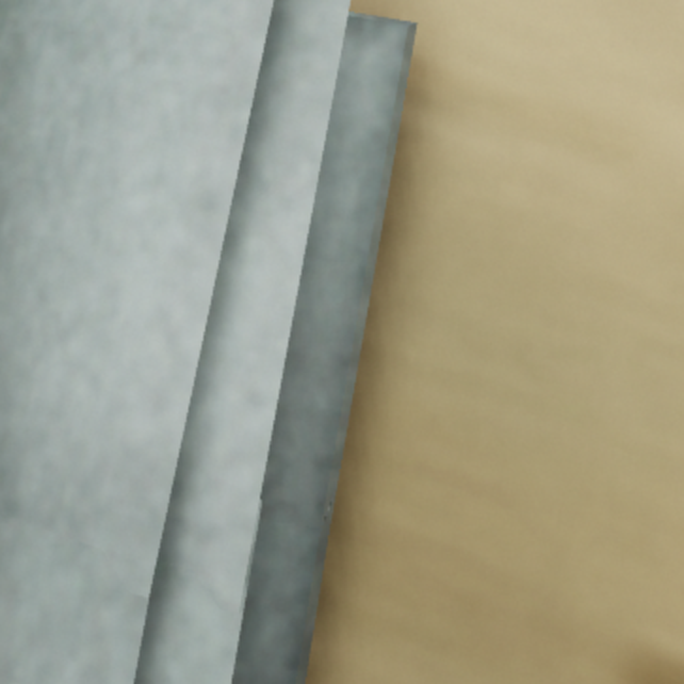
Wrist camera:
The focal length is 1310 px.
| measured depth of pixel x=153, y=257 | 15.1 centimeters |
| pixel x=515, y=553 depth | 19.3 centimeters |
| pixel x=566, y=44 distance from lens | 19.5 centimeters |
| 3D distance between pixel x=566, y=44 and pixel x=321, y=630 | 9.4 centimeters |
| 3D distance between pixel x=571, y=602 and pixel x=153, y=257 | 8.3 centimeters |
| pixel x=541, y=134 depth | 19.5 centimeters |
